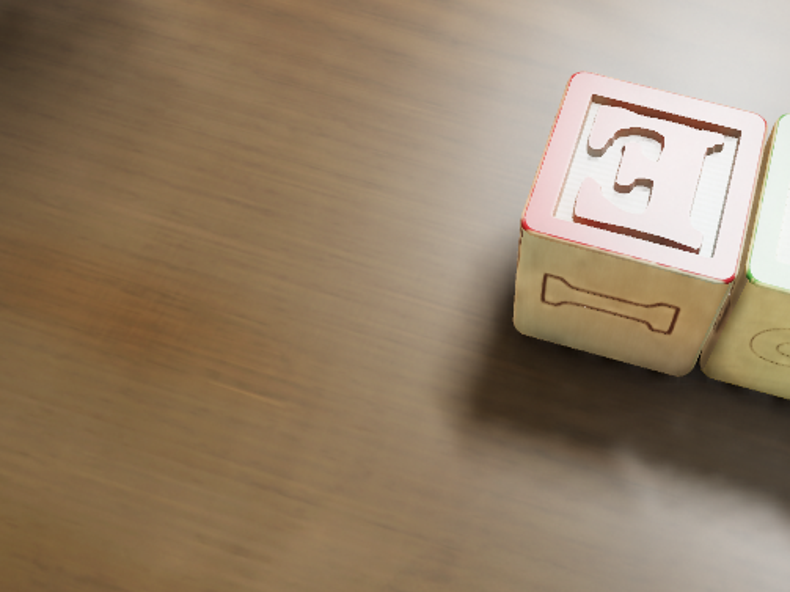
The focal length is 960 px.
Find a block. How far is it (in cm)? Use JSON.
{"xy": [668, 192], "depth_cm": 13.2}
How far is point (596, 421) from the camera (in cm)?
15.0
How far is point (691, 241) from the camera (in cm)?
12.9
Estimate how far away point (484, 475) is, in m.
0.145
